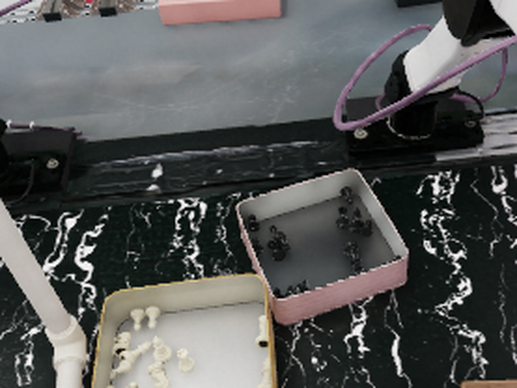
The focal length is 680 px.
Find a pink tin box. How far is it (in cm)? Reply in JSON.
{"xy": [308, 235], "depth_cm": 88.0}
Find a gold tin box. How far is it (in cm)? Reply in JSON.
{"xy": [224, 353], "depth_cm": 76.4}
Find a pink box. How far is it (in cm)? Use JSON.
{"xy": [221, 0], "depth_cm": 123.1}
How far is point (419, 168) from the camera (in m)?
0.977
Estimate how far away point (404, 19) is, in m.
1.244
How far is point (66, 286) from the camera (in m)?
0.846
